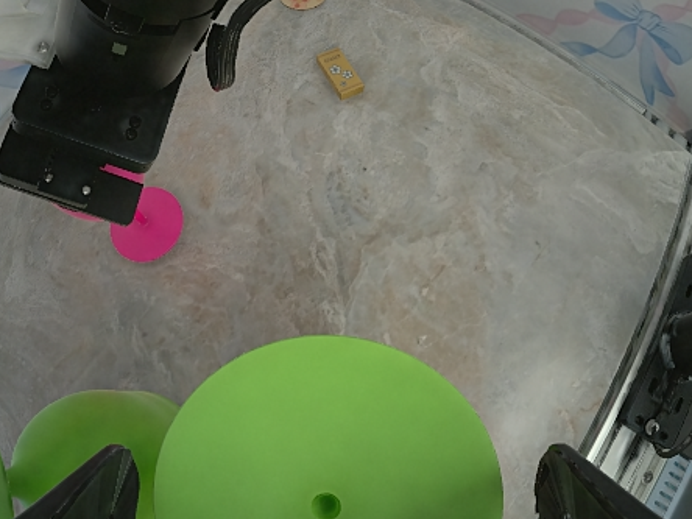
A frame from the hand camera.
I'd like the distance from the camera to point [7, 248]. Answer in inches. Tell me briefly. Somewhere near 16.4 inches.
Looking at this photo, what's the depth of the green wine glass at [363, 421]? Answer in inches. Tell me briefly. Roughly 3.9 inches.
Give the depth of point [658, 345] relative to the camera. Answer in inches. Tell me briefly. Around 15.7 inches.
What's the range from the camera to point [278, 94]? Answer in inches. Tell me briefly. I'd say 18.7 inches.
